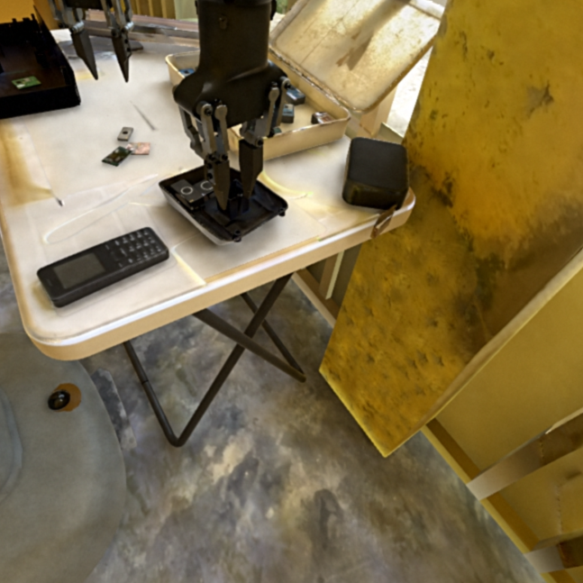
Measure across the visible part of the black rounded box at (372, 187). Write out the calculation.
Physical size ≈ 8.0 cm
Edge pixels: (343, 184), (407, 192)
Apparent size = √((407 - 343)² + (192 - 184)²) = 64 px
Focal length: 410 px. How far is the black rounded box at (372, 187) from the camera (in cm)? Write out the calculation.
Distance from the camera = focal length × physical size / apparent size = 410 × 8.0 / 64 = 51.2 cm
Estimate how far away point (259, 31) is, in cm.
27.5
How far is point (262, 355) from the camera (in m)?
0.872
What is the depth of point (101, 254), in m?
0.427
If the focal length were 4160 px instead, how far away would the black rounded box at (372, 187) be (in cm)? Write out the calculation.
Distance from the camera = focal length × physical size / apparent size = 4160 × 8.0 / 64 = 520.0 cm
